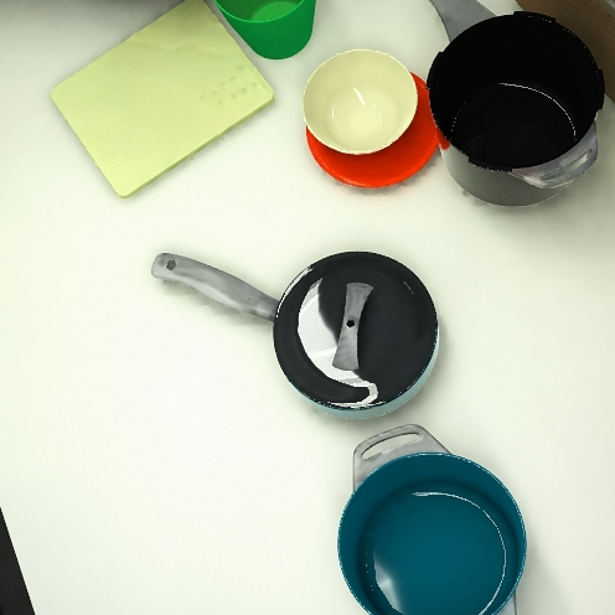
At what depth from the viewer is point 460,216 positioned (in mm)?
988

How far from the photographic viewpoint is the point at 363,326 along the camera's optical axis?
92.9 centimetres

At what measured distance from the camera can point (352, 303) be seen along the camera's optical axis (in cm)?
92.7

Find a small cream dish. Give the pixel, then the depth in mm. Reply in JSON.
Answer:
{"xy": [355, 86], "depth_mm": 1020}

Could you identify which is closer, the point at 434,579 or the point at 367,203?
the point at 434,579

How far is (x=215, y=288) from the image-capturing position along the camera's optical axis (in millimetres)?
970

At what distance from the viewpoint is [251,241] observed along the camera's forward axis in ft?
3.297

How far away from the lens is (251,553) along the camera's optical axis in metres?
0.932

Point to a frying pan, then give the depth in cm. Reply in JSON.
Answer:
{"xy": [222, 284], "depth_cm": 97.0}

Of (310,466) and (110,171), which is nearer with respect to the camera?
(310,466)

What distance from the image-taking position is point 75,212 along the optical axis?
103.2 centimetres

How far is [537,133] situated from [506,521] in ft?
0.924

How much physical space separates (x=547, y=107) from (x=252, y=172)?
0.220 metres

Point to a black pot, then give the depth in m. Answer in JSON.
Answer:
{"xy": [505, 107], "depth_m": 1.009}

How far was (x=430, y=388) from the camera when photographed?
951 millimetres

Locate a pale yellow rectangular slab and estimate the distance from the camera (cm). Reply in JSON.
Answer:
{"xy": [187, 72], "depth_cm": 104.7}

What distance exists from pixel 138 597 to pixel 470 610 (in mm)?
222

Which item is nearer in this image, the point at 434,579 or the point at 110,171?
the point at 434,579

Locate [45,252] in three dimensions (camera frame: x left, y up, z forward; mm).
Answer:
(194, 41, 1025)

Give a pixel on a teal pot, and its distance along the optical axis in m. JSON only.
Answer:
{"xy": [451, 508], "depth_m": 0.921}

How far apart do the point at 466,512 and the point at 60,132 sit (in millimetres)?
421

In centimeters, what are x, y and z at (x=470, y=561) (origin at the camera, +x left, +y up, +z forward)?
(-10.7, -16.6, 90.8)
